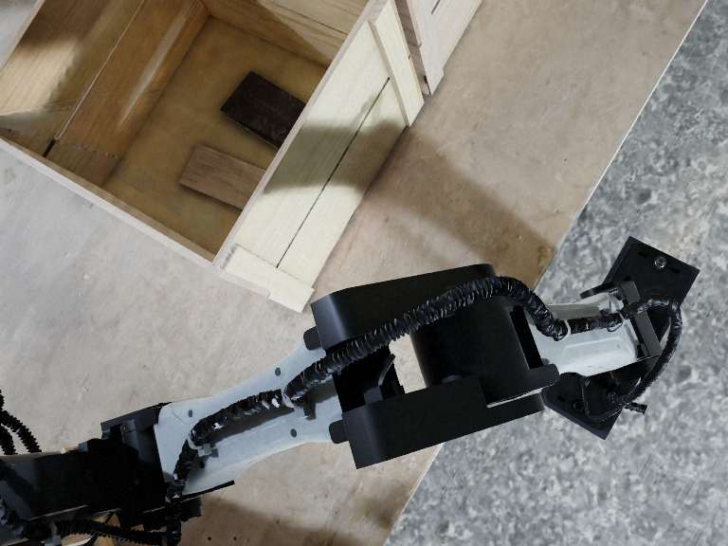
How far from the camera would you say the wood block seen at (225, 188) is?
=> about 83.4cm
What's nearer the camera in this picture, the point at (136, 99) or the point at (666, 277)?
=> the point at (666, 277)
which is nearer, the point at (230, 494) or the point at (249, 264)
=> the point at (249, 264)
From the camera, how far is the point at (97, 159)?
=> about 85.0cm
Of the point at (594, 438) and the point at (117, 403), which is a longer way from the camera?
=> the point at (594, 438)
